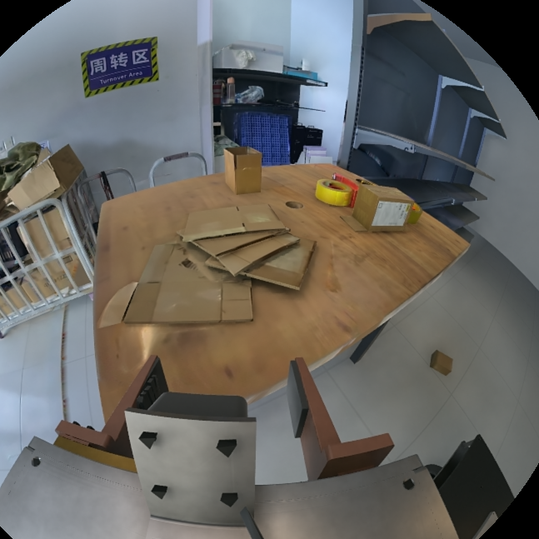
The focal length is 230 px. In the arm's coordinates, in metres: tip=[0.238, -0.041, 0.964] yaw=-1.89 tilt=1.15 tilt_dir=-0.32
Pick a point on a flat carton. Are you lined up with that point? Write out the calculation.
Flat carton: at (238, 266)
Going straight down, the gripper lands at: (241, 461)
Error right in the picture ~ 0.001 m
Error up in the picture ~ 0.232 m
Picture right, in the arm's axes = (cos(yaw), sin(yaw)) = (cos(-1.89), sin(-1.89)) = (-0.314, -0.949)
Picture up, in the arm's axes = (-sin(yaw), cos(yaw)) = (0.949, -0.314)
Move = error right * picture right + error up * picture up = 0.001 * (-0.314, -0.949) + 0.232 * (0.949, -0.314) = (0.220, -0.074) m
Target = tip + move = (0.238, -0.041) + (0.220, -0.074) = (0.458, -0.115) m
Length of the move = sqrt(0.220**2 + (-0.074)**2) = 0.232 m
Lined up (within 0.02 m)? 0.232 >= 0.02, so no
